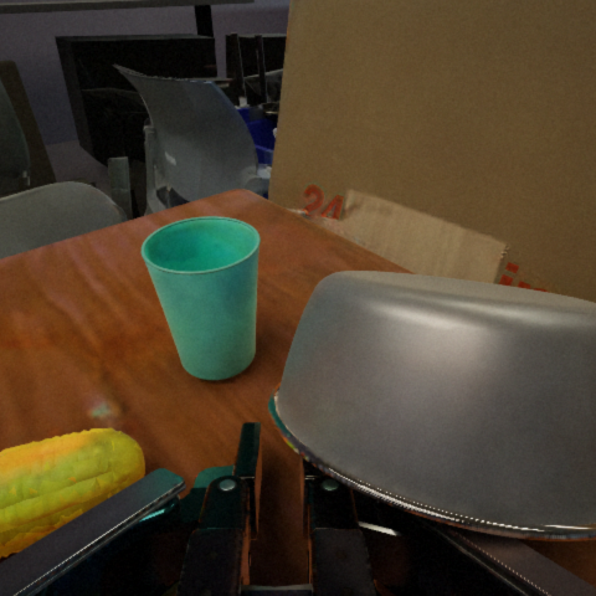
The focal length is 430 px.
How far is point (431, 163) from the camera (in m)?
0.285
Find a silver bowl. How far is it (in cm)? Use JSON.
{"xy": [441, 441], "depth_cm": 9.8}
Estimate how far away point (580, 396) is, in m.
0.097
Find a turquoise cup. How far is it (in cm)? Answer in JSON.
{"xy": [190, 292], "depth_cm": 16.9}
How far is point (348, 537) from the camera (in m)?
0.093
